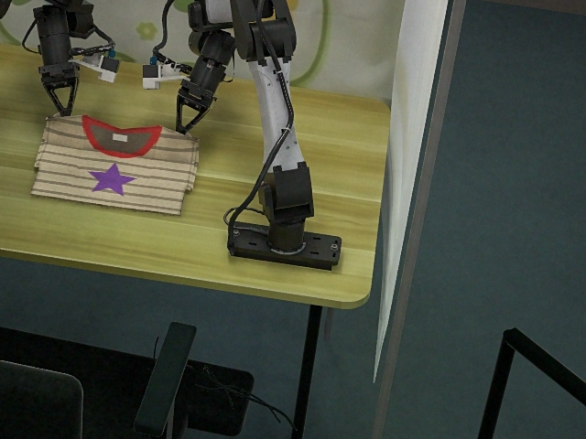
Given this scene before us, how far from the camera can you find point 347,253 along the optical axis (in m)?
3.12

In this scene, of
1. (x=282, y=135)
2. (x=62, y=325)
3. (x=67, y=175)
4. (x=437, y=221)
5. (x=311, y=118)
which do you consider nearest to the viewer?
(x=282, y=135)

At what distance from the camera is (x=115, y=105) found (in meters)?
3.38

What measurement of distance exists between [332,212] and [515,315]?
3.499 ft

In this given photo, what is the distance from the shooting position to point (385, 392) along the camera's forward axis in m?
2.77

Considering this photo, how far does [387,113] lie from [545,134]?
1339 millimetres

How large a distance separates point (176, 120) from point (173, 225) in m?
0.23

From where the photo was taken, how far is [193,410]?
3.19 meters

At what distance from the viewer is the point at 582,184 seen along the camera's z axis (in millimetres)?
4548

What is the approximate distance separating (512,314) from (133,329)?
901 mm

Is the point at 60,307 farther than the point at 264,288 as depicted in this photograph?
Yes

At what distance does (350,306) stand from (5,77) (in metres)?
0.88

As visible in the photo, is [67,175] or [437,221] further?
[437,221]

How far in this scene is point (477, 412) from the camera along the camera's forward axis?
388.2 cm

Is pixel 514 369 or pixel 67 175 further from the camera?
pixel 514 369

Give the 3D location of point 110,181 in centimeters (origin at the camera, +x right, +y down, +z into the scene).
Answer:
(-33.4, -7.0, 318.9)

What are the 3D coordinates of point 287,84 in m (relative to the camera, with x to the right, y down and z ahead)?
(-0.009, -0.233, 3.002)

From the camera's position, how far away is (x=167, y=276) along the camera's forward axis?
119.36 inches

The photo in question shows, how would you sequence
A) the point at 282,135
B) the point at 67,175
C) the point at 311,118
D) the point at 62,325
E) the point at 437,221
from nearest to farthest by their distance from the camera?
the point at 282,135, the point at 67,175, the point at 311,118, the point at 62,325, the point at 437,221

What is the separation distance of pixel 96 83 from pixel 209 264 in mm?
562

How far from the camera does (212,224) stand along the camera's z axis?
3.14 meters

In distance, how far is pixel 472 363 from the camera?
13.115 ft

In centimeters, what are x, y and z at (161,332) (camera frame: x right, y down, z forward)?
(-30.0, 25.8, 397.4)
